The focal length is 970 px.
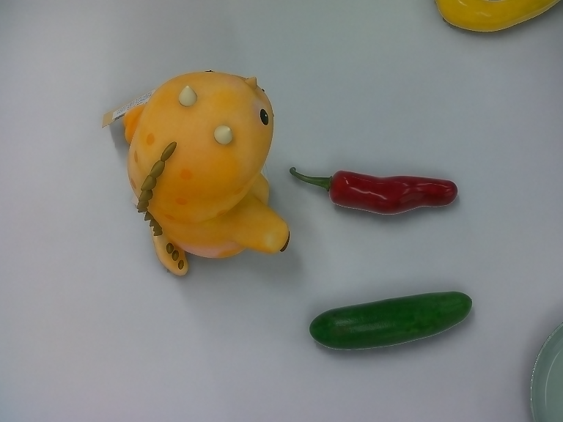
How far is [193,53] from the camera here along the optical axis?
1.054 meters

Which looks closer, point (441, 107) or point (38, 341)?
point (38, 341)

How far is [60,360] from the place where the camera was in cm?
95.7

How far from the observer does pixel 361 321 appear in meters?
0.949

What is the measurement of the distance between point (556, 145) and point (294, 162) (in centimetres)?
29.2

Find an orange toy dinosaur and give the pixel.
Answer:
(187, 202)

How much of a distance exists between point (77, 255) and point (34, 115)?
0.158 meters

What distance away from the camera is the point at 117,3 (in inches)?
41.77

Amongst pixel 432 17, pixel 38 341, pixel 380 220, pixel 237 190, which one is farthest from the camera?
pixel 432 17

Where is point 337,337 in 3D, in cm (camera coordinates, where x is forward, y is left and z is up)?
(95.2, -5.5, -12.4)

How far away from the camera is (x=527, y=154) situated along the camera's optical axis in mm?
1061

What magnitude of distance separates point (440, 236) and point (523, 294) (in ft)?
0.346

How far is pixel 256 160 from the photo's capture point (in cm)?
82.7

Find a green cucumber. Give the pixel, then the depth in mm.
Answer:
(439, 313), 962 mm

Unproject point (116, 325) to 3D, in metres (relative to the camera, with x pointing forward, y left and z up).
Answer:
(0.971, 0.166, -0.115)

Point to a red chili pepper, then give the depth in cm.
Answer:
[352, 188], 98.4 cm

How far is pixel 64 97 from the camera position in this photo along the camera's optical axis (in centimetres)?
102.8

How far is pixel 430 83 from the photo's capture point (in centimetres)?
107.2

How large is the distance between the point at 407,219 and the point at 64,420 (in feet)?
1.330

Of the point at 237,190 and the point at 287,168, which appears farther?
the point at 287,168
